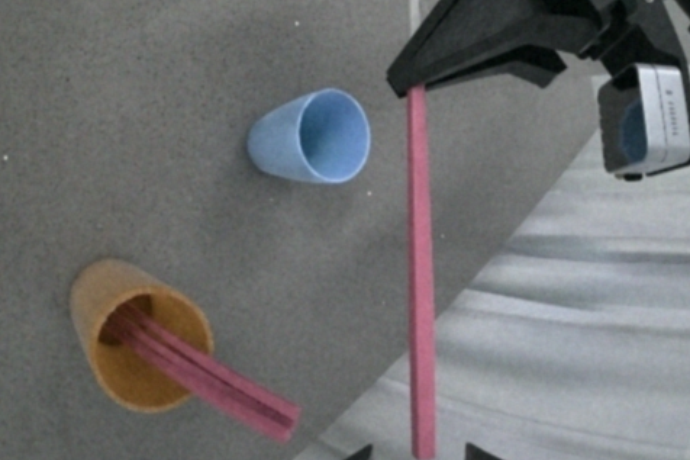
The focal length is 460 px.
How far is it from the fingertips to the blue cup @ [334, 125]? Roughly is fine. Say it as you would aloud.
Thirteen inches
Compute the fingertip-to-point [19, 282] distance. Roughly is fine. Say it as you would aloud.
Thirteen inches
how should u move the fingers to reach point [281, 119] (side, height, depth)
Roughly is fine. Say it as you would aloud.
Four inches left, five inches up, nine inches forward
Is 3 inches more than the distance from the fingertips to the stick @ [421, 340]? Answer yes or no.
Yes
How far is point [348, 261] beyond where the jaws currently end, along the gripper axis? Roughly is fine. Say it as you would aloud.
Fifteen inches
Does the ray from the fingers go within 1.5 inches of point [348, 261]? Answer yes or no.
No
